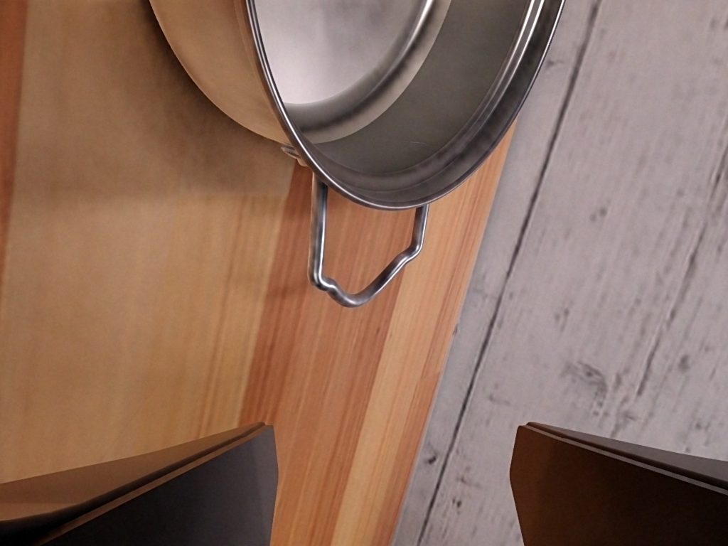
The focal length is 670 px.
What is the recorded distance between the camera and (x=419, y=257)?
206mm

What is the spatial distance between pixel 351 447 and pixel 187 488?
0.541 ft

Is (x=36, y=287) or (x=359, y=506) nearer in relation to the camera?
(x=36, y=287)

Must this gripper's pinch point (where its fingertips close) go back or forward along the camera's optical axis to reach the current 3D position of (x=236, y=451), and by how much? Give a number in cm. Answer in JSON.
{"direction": "back", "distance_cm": 2.9}

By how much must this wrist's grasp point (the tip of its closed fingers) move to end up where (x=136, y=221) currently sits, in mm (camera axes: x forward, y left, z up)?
(15, 44, 35)

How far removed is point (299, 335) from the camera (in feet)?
0.55

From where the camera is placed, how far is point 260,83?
3.51 inches

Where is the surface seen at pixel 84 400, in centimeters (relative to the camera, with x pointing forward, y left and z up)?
(12.1, 5.0, -2.3)

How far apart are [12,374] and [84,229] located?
26 millimetres

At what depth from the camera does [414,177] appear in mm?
131

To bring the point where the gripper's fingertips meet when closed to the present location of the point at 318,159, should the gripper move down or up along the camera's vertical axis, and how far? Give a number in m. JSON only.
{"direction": "up", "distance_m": 0.044}

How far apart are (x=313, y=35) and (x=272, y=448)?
0.08 metres

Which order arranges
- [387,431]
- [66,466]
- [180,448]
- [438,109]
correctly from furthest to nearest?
[387,431] > [438,109] > [66,466] > [180,448]

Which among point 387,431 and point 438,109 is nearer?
point 438,109

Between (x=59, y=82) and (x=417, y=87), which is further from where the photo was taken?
(x=417, y=87)

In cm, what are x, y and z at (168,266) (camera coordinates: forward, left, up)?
(12.5, 3.7, 0.1)

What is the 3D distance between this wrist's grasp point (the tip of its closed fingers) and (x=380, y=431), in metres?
0.13

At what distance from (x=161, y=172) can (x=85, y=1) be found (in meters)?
0.03

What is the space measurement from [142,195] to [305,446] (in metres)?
0.10

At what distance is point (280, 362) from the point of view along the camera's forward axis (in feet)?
0.54

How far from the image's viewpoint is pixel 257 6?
0.12 meters

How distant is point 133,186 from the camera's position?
0.370 feet

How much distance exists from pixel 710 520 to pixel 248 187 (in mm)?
106

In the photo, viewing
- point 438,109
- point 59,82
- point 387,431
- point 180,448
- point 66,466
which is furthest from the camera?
point 387,431

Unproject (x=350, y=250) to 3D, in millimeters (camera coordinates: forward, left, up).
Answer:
(174, 3, 6)

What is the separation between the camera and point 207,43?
0.10 m

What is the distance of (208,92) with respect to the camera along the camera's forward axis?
110 mm
